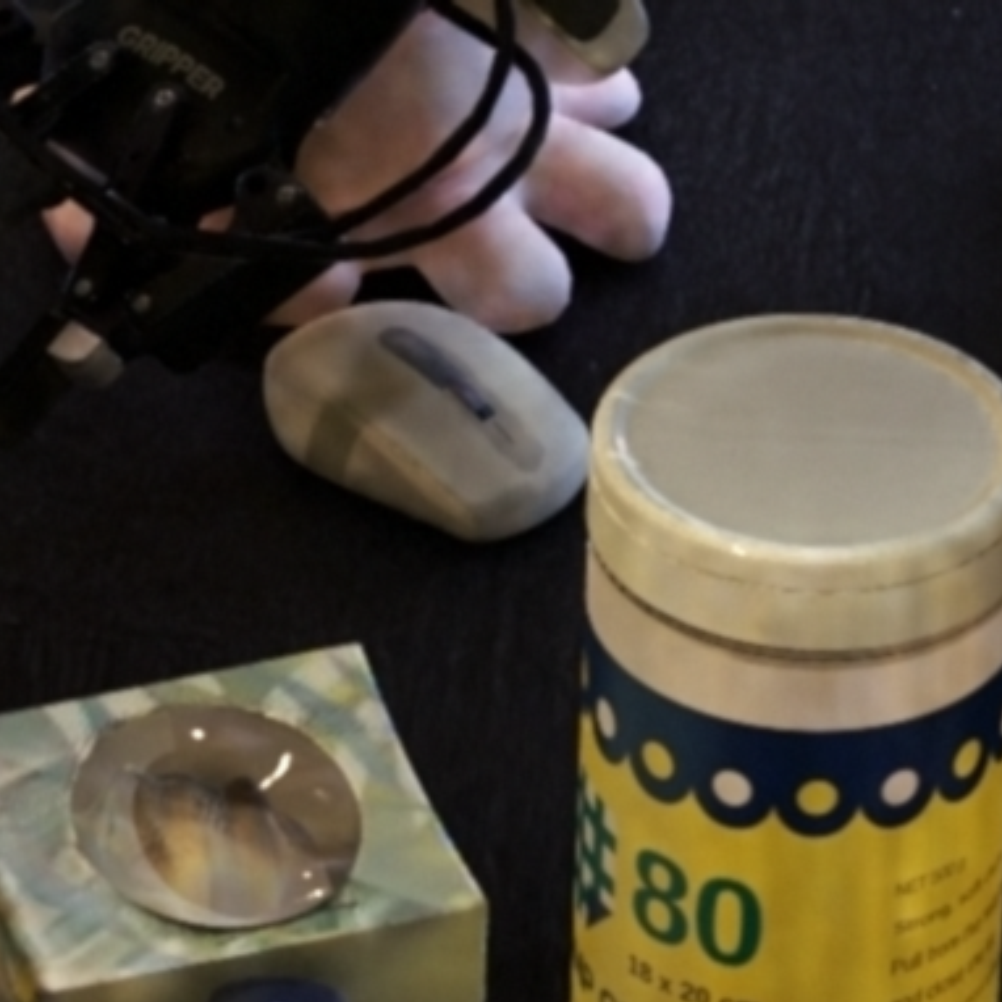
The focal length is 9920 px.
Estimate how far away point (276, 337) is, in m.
2.795
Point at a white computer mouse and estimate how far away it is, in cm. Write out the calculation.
Location: (415, 371)
Edge pixels: (282, 341), (579, 489)
Size in the image = √((579 − 282)² + (489 − 341)²) = 332 px
Actual size ≈ 9.3 cm
Depth = focal length × actual size ÷ size in the image = 9920 × 9.3 ÷ 332 = 277.9 cm
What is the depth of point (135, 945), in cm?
235.3
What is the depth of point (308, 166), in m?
2.777
